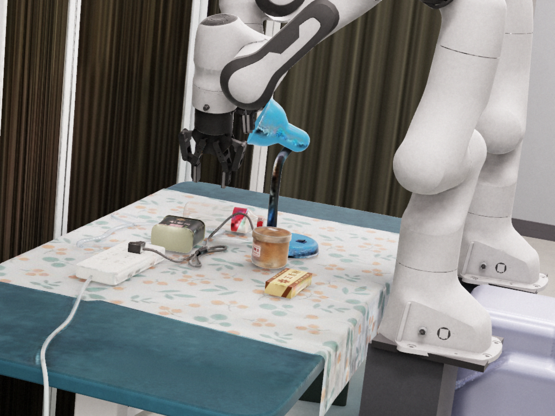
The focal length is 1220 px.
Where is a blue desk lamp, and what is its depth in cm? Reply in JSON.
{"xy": [272, 122], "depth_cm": 261.9}
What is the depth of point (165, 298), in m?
2.28
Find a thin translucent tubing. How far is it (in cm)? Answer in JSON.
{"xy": [116, 228], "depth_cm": 268.6}
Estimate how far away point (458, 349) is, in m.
2.13
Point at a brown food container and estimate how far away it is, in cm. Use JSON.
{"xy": [265, 258], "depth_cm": 252.4}
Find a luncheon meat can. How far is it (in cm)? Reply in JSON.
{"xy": [173, 240], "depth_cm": 257.9}
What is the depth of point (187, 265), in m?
2.50
